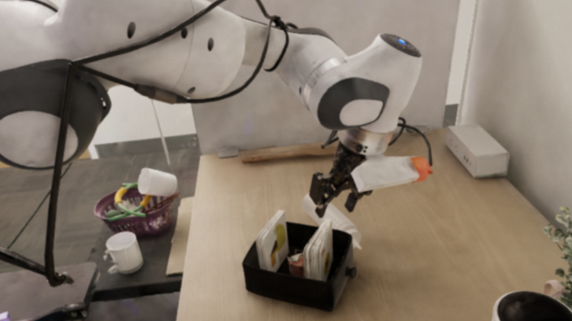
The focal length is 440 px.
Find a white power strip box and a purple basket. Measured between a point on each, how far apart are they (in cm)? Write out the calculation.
White power strip box: pixel (482, 154), depth ~ 100.5 cm
Purple basket: pixel (142, 225), depth ~ 119.1 cm
Difference across the image ~ 86.3 cm
Depth difference = 119.1 - 100.5 = 18.6 cm
Straight-line distance = sqrt(difference across the image**2 + depth difference**2) = sqrt(86.3**2 + 18.6**2) = 88.3 cm
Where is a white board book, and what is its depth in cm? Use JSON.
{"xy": [320, 246], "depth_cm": 70.9}
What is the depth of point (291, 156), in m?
1.189
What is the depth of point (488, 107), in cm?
111.8
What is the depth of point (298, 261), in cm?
78.4
